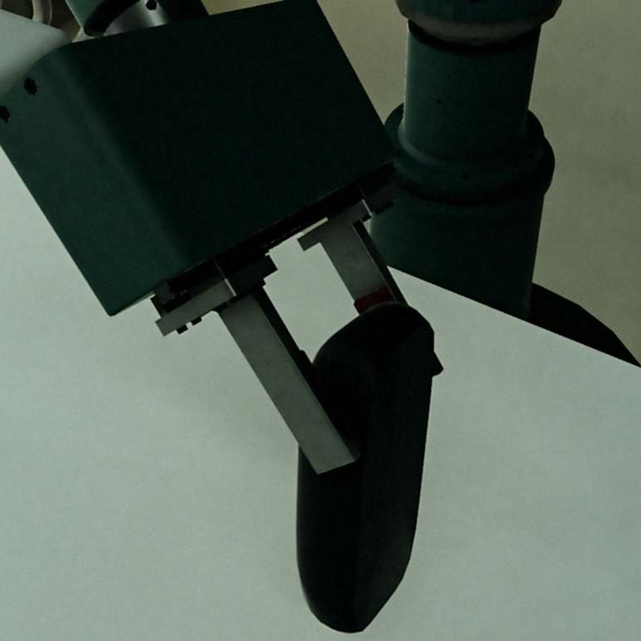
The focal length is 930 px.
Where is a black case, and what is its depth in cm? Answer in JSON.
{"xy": [390, 419], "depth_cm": 33.2}
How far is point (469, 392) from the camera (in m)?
0.54
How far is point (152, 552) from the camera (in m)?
0.48
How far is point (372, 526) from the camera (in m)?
0.34
